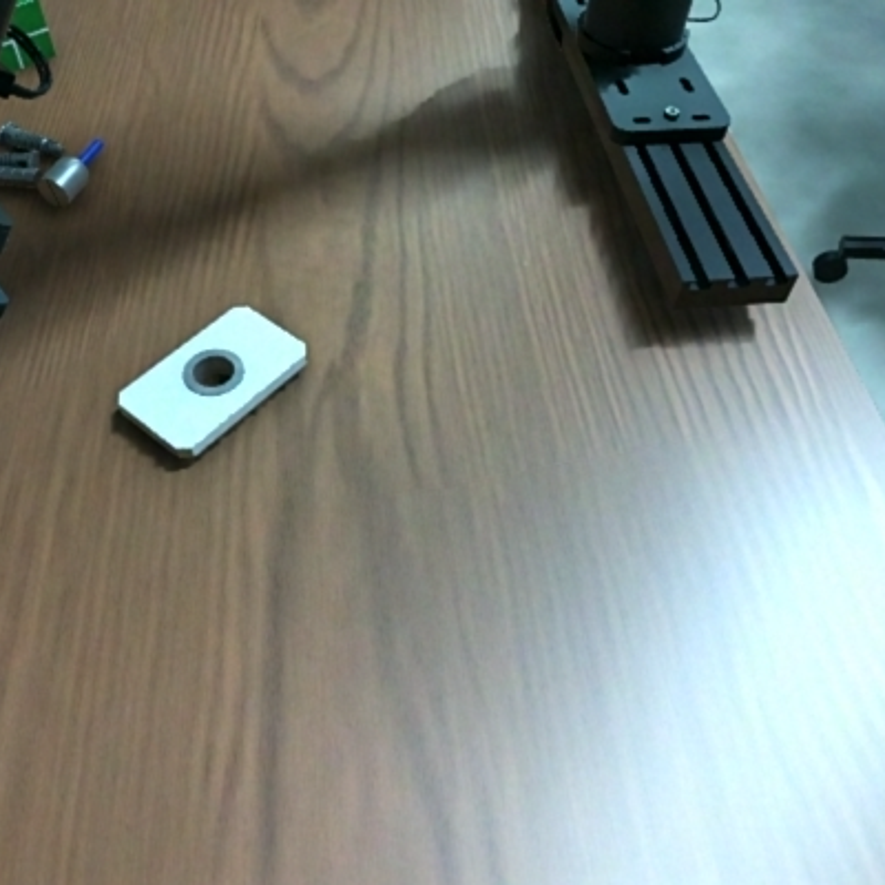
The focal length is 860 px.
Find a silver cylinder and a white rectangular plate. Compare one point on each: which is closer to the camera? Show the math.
Silver cylinder: pixel (60, 191), depth ≈ 50.9 cm
White rectangular plate: pixel (160, 397), depth ≈ 41.5 cm
Comparison: 41.5 < 50.9
Answer: white rectangular plate
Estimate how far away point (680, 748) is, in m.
0.330
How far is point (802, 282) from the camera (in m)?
0.486
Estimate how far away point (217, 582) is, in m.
0.371
